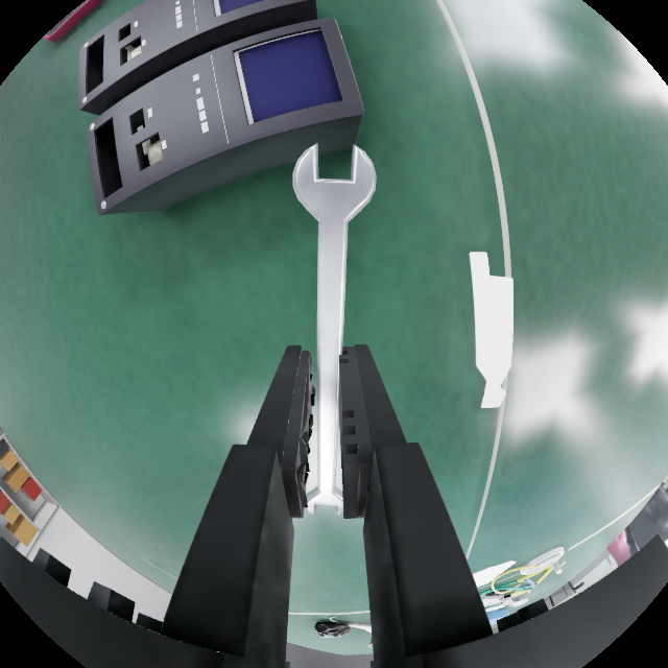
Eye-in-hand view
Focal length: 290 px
Measured point to point, the dark grey enclosure seen at column 218, row 125 and the electronic module seen at column 295, row 77 are 27 mm apart.
Between the silver wrench seen at column 329, row 198 and the surface at column 507, row 532, the one lying at greater depth is the surface at column 507, row 532.
The camera is separated from the dark grey enclosure seen at column 218, row 125 by 64 mm.
The depth at the electronic module seen at column 295, row 77 is 60 mm.
Measured from the camera, the surface at column 153, row 173 is 68 mm away.
Taking depth into account, the surface at column 498, row 102 and the silver wrench seen at column 329, row 198 are 121 mm apart.
